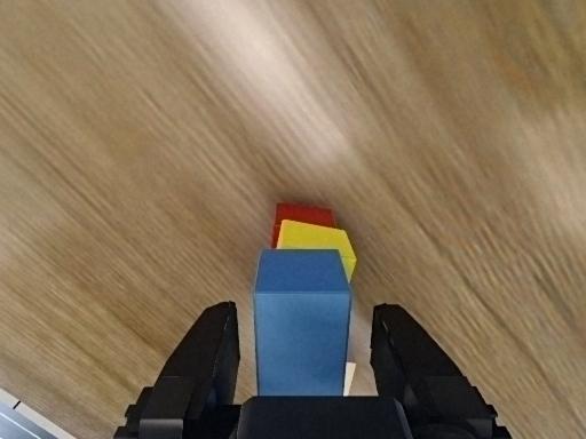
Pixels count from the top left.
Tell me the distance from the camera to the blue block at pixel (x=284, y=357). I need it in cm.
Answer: Roughly 11.1 cm.
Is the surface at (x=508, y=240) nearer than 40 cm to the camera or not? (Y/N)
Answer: Y.
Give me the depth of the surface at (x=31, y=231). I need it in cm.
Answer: Roughly 19.2 cm.
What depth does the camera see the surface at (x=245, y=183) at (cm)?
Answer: Roughly 18.2 cm.
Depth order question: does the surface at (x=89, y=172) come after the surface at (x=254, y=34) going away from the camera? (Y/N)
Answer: Y.
